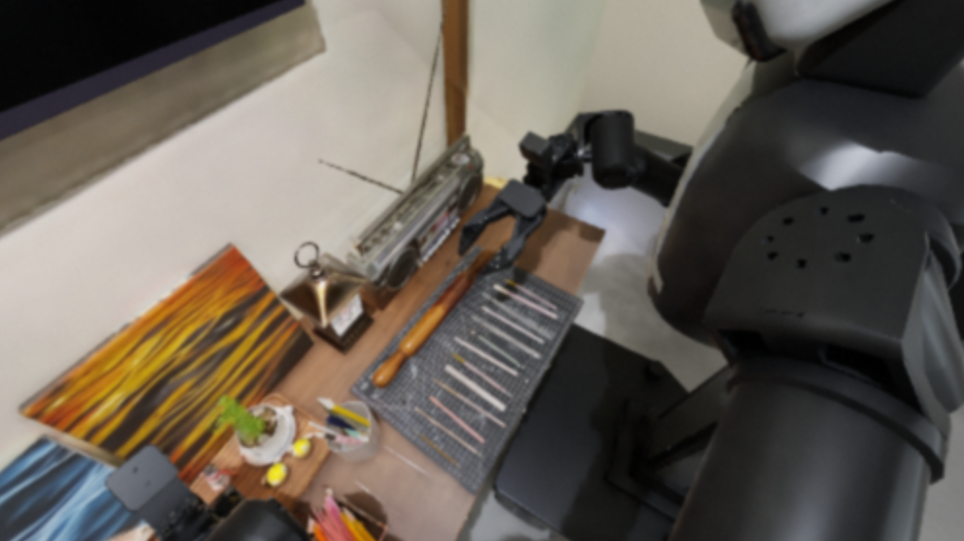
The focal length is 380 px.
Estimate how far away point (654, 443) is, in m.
0.98
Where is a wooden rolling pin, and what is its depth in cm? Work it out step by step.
Pixel: (456, 295)
Endpoints: (376, 386), (489, 250)
Apparent size = sqrt((489 - 376)^2 + (386 - 250)^2) = 177 px
Physical size ≈ 39.3 cm
Distance from the camera = focal length * physical size / apparent size = 380 * 39.3 / 177 = 84.4 cm
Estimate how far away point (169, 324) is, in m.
0.58
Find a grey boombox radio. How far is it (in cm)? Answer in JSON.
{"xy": [449, 200], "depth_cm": 95.0}
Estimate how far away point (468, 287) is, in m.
0.88
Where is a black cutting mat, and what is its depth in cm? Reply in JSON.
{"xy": [433, 351], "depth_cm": 80.9}
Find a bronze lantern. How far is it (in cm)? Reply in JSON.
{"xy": [342, 328], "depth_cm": 78.8}
